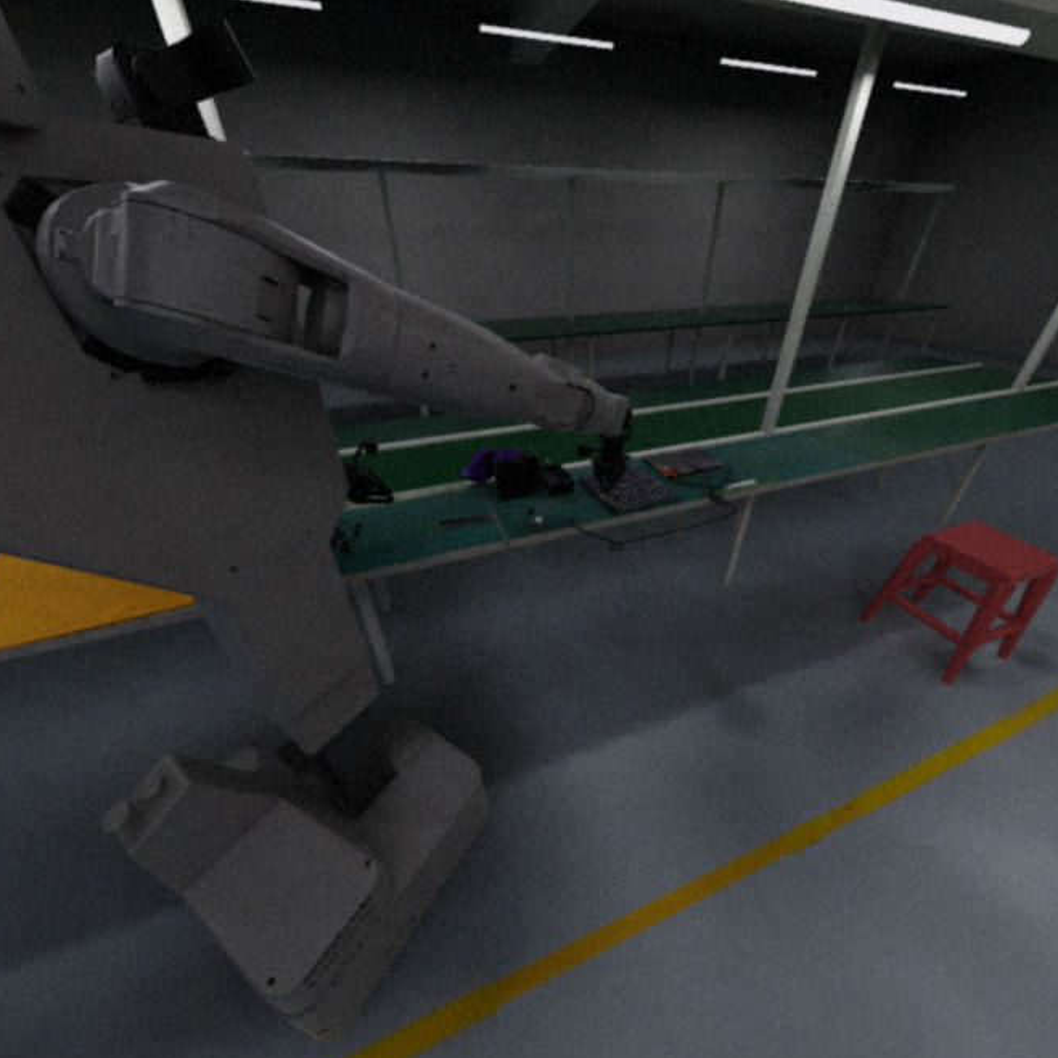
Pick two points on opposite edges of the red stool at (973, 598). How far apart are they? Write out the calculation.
True size ≈ 48.9 cm
Opposite edges: (908, 551), (1021, 634)
Size in the image = √((1021 − 908)² + (634 − 551)²) = 140 px
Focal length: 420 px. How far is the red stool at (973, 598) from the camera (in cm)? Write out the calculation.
Depth = focal length × true size ÷ size in the image = 420 × 48.9 ÷ 140 = 146.7 cm
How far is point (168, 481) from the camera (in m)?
0.48
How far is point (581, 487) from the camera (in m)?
1.26
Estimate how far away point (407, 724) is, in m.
1.16
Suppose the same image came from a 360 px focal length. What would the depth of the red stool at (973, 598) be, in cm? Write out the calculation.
Depth = focal length × true size ÷ size in the image = 360 × 48.9 ÷ 140 = 125.7 cm
